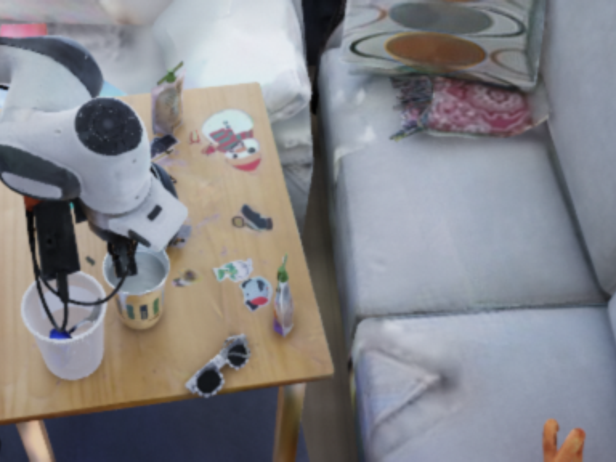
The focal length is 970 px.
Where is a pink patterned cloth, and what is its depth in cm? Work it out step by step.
Position in the image: (464, 103)
Endpoints: (393, 109), (550, 102)
Size in the image = sqrt((550 - 393)**2 + (109 - 102)**2) = 157 px
Physical size ~ 38.4 cm
Distance = focal length * physical size / size in the image = 970 * 38.4 / 157 = 237.2 cm
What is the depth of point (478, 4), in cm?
240.8
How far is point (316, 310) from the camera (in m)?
1.500
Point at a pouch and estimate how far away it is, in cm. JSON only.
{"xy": [279, 321], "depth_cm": 144.8}
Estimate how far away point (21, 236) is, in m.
1.571
